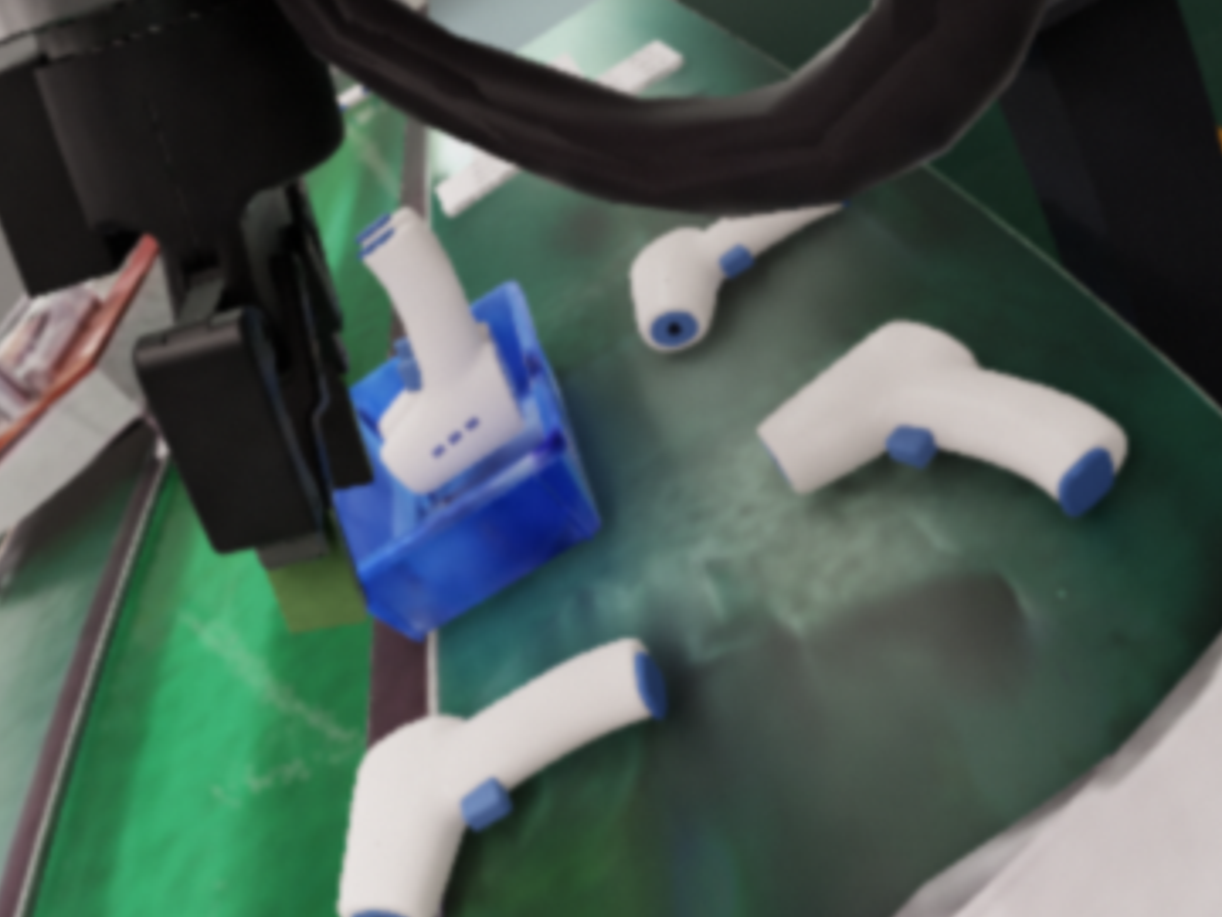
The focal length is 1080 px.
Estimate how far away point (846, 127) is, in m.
0.133
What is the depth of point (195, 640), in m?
0.788
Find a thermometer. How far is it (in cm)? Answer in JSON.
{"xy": [419, 823], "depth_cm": 40.5}
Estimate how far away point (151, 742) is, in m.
0.722
